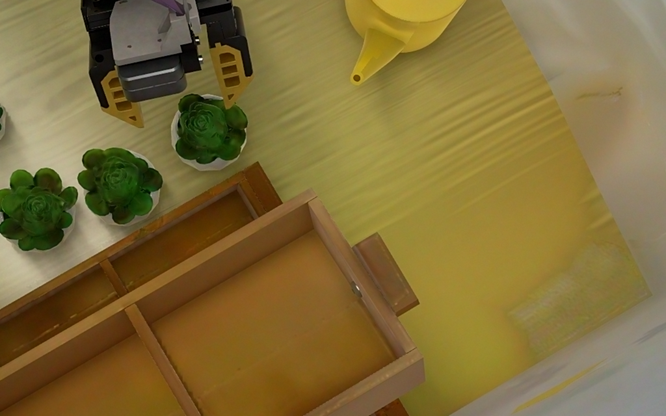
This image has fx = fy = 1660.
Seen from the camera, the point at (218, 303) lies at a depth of 1014 mm.
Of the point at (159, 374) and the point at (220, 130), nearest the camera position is the point at (159, 374).
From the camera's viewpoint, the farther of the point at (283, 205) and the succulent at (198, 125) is the succulent at (198, 125).
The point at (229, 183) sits 1304 mm from the camera.
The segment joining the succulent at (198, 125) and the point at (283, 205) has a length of 310 mm.
